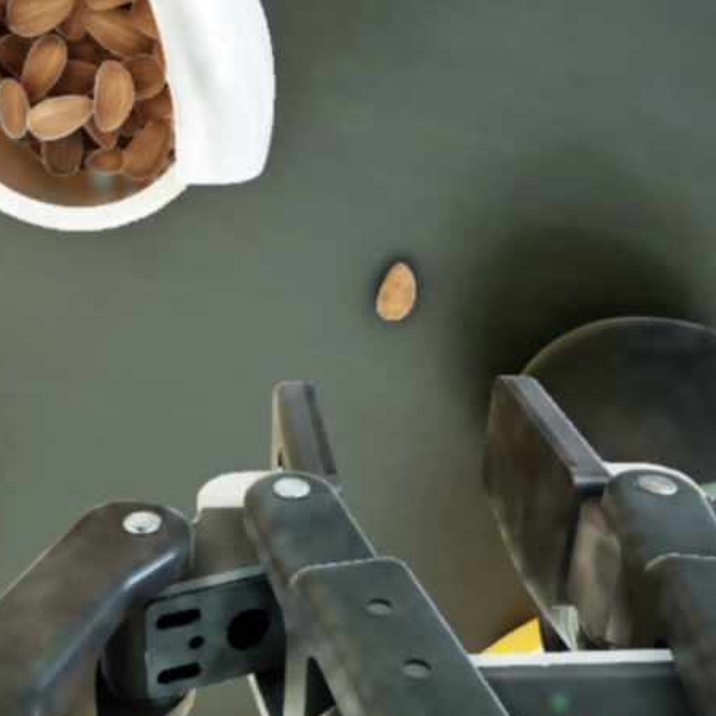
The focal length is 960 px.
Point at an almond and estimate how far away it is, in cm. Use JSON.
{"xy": [389, 307], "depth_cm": 34.6}
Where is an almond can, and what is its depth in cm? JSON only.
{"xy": [85, 64], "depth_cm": 28.0}
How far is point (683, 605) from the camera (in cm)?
9.3
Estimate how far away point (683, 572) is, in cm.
9.7
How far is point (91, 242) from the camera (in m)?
0.343
